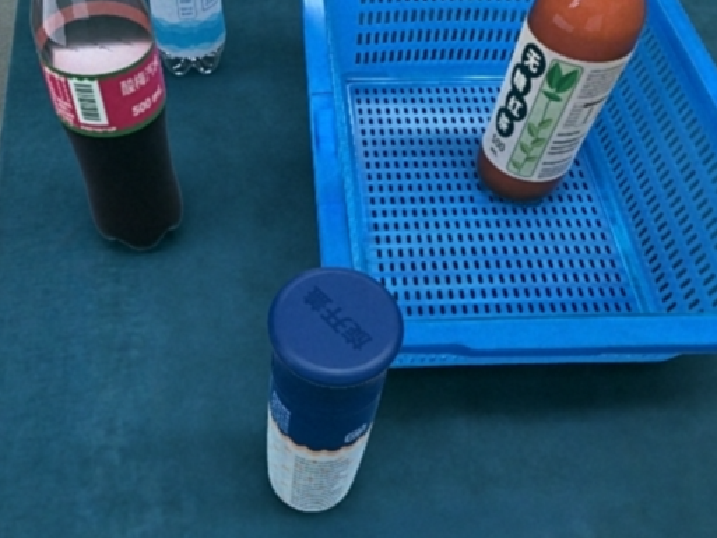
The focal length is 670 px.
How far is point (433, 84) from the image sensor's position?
0.590m

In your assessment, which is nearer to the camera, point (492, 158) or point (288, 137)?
point (492, 158)

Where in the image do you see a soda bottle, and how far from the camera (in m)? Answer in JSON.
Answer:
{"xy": [132, 157], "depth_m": 0.387}

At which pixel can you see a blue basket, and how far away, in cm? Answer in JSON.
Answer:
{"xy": [341, 186], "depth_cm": 37.9}

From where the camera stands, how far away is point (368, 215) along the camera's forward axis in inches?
19.72

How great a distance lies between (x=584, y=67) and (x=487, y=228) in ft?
0.433

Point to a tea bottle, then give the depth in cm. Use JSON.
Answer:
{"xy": [568, 46], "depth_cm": 40.7}

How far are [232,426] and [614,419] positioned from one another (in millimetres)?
237

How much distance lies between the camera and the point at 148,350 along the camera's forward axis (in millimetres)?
422

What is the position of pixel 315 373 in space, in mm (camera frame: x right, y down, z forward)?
(-16, 37, 234)

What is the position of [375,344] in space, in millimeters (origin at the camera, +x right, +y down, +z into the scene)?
(5, 27, 243)

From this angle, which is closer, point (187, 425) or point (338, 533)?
point (338, 533)

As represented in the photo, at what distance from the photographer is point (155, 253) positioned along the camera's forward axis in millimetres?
465

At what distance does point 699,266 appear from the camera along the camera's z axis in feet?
1.458

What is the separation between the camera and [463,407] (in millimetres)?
426

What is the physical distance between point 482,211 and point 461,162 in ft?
0.165

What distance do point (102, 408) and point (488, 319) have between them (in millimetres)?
234

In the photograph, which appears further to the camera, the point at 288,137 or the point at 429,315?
the point at 288,137

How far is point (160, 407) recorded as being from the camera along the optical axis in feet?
1.316

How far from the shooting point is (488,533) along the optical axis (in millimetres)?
384
